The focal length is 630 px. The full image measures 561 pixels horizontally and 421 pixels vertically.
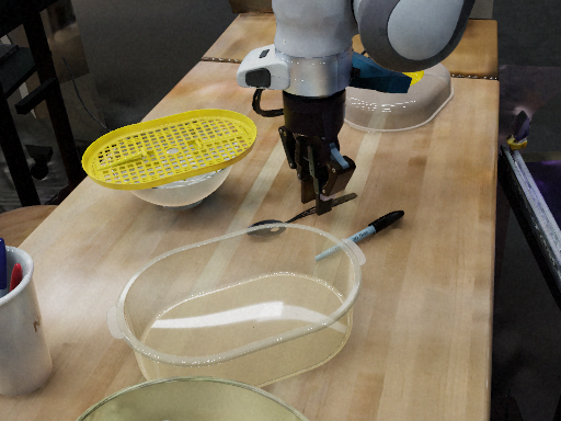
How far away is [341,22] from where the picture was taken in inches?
26.54

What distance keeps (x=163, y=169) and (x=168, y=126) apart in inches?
4.52

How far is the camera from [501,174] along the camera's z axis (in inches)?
44.97

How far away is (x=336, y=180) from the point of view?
0.755 m

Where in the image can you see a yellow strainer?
[100,145]

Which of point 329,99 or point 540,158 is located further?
point 540,158

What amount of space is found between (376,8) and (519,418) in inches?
50.97

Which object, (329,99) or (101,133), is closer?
(329,99)

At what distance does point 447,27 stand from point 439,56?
0.100ft

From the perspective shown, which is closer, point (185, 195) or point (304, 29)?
point (304, 29)

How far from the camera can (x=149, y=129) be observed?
0.903 meters

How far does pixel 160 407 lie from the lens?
1.831 feet

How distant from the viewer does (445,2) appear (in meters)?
0.575

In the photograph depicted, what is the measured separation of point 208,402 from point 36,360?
0.617ft

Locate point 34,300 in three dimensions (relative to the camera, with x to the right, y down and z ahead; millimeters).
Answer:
(-231, 85, 596)

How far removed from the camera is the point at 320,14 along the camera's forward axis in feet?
2.145

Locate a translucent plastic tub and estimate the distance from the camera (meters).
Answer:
[182,316], 0.706 meters

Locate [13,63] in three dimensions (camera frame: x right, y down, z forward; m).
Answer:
(-0.916, -0.506, 2.176)

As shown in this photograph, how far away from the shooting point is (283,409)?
527 millimetres
